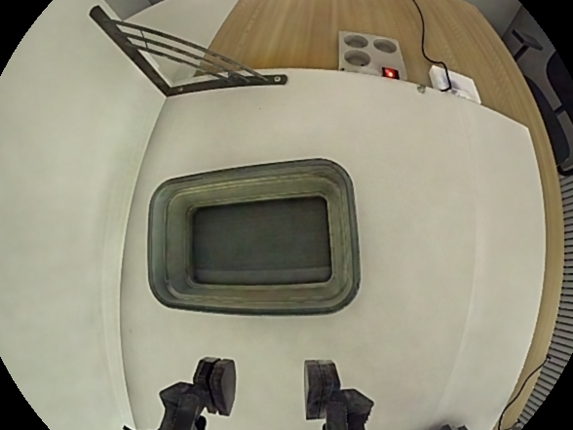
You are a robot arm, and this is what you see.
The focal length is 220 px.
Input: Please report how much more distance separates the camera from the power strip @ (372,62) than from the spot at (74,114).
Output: 3.9 in
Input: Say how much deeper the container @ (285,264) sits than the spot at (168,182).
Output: 1.3 in
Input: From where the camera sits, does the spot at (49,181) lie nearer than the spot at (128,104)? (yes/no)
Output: yes
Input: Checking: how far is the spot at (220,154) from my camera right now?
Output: 9.3 in
